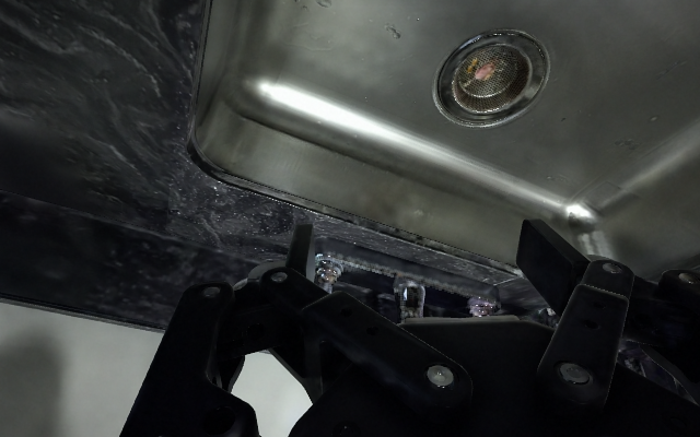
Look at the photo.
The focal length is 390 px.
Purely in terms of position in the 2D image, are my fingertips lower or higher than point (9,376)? higher
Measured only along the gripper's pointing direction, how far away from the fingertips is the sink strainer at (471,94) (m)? 0.310 m
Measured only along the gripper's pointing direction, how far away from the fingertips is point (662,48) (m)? 0.242 m
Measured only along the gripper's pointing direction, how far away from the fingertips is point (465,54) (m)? 0.269 m
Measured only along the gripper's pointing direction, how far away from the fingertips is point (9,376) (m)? 0.093 m
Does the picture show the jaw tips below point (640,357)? no
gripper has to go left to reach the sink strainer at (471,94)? no
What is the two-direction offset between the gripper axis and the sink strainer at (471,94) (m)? right: 0.121 m, then up: 0.026 m
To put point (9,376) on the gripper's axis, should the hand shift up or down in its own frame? down
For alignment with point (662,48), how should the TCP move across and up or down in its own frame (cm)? right: 27.8 cm, then up: 7.5 cm
